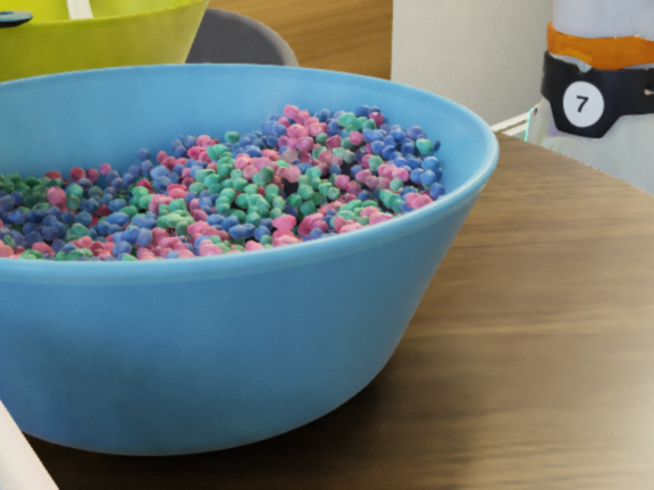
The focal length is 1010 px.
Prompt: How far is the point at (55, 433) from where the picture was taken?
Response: 23.9 centimeters.

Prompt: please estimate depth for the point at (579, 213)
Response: Roughly 40.2 centimeters.

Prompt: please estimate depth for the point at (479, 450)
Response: It's roughly 25.2 centimeters from the lens.

